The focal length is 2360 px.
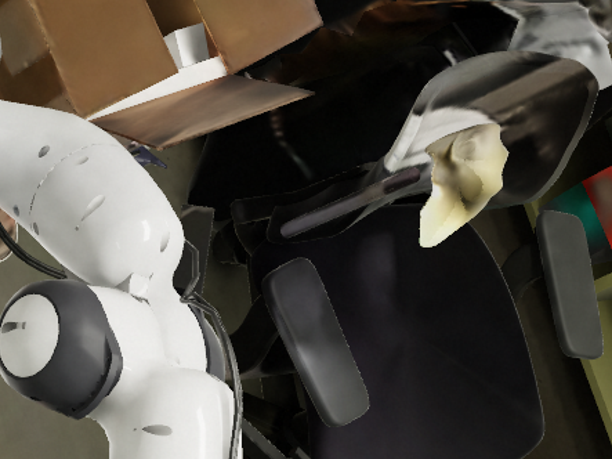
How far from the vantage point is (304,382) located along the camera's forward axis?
3.139 meters

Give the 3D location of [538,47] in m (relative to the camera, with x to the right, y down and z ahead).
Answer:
(0.368, -0.288, 3.755)

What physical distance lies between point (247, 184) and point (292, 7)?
91.6 centimetres

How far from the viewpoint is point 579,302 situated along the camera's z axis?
11.704ft

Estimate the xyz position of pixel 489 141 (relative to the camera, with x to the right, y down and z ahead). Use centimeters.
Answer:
(23.5, -11.2, 302.4)

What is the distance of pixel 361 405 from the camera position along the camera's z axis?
3173mm

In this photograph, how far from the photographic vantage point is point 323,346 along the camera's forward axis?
3160 mm

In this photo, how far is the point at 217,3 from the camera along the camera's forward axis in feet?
9.466

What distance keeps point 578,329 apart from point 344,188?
0.506 meters

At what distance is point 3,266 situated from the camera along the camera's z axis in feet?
11.545

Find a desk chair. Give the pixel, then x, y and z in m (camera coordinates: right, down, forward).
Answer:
(330, 255), at (0.036, 0.037, 3.377)

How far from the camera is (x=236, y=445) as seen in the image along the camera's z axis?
6.145 ft

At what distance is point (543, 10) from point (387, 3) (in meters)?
0.393

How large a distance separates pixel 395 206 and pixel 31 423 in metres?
0.627

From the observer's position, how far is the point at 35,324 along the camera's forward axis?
1.890 metres
